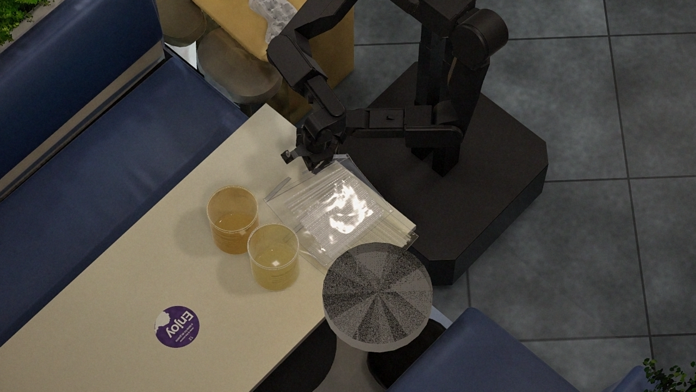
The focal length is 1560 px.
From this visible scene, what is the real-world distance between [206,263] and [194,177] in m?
0.281

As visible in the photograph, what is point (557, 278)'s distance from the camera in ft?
17.607

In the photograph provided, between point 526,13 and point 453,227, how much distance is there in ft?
3.576

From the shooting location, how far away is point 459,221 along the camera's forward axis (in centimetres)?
518.9

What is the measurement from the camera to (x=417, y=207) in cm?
521.5

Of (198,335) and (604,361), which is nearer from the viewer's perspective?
(198,335)

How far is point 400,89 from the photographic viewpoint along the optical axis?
17.792 ft

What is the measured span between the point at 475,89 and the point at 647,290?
1.367m

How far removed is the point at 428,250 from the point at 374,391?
496 millimetres

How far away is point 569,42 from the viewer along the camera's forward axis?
228.28 inches

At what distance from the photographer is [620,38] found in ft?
19.048

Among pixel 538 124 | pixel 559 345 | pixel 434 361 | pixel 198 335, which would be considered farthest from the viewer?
pixel 538 124

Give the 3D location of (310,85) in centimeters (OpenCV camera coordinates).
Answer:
(-10.2, -30.4, 427.5)

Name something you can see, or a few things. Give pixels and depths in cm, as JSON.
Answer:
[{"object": "orange clear container", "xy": [225, 216], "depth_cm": 449.3}]

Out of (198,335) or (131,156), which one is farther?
(131,156)

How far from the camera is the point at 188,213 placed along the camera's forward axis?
14.764ft

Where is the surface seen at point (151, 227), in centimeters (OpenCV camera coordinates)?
(-56.6, 9.0, 448.1)

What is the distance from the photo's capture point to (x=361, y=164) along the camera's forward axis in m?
5.289
